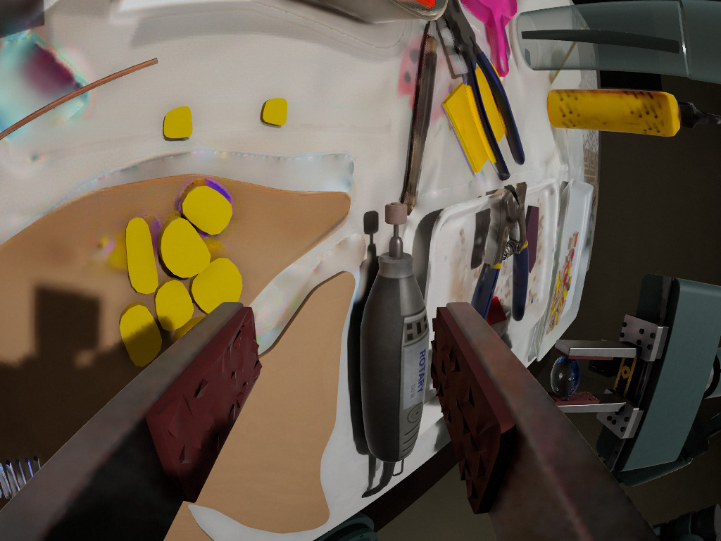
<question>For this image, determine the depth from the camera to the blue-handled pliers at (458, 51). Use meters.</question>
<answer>0.222</answer>
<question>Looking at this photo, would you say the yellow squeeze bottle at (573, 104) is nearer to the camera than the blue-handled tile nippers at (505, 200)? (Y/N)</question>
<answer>N</answer>
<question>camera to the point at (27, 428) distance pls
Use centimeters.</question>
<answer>9.8</answer>
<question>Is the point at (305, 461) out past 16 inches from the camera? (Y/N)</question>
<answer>N</answer>
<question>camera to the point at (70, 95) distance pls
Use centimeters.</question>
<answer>9.3</answer>
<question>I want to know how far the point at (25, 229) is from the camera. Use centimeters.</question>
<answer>9.2</answer>
